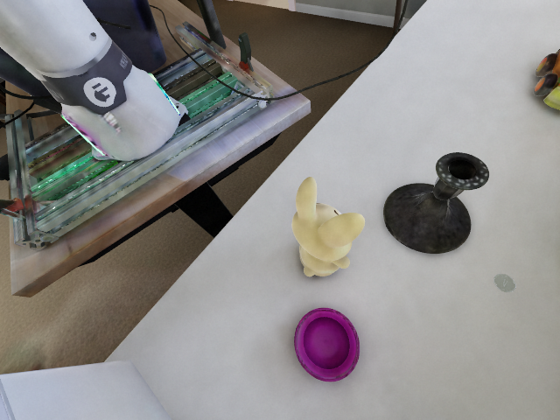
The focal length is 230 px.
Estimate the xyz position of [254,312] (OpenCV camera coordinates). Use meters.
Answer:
(-0.030, 0.118, 0.270)

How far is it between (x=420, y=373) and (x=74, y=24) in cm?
53.1

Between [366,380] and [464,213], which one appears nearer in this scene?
[366,380]

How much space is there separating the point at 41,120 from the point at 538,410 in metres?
1.00

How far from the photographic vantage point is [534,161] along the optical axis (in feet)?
0.98

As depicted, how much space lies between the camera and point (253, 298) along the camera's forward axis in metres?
0.28

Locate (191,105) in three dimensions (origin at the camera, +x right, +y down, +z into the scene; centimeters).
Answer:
(-17.5, -20.7, 46.3)

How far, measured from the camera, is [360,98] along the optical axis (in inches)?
16.00

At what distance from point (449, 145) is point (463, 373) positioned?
27.7 cm

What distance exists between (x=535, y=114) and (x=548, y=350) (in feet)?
1.03

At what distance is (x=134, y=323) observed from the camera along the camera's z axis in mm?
1161

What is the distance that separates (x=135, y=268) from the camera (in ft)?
4.28

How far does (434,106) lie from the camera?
0.37m

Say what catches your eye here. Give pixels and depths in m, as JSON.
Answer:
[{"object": "yellow bunny toy", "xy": [312, 230], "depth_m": 0.201}, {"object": "purple cup", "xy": [336, 353], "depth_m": 0.234}, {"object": "black candle holder", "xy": [437, 206], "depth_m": 0.250}, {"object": "grey-green oval disc", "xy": [506, 280], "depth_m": 0.236}]

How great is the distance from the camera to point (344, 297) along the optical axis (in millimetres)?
262

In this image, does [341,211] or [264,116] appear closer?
[341,211]

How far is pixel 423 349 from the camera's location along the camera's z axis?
228 mm

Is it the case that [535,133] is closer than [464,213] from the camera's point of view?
No
